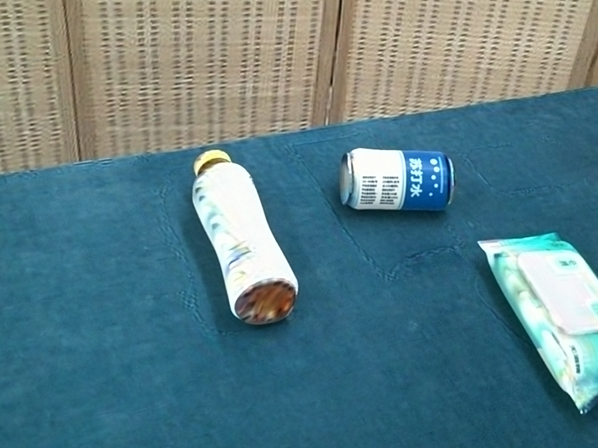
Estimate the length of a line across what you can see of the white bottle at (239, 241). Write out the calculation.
Real span ≈ 5.7 cm
Endpoints: (216, 250), (270, 231)
Span in the image = √((270 - 216)² + (250 - 231)²) = 57 px
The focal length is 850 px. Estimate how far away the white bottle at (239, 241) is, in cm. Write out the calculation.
Distance from the camera = focal length × real span / span in the image = 850 × 5.7 / 57 = 85.0 cm
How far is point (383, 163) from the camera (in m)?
0.93
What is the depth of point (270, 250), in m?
0.80
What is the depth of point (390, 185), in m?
0.92
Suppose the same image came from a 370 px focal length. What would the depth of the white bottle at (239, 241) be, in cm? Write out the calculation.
Distance from the camera = focal length × real span / span in the image = 370 × 5.7 / 57 = 37.0 cm
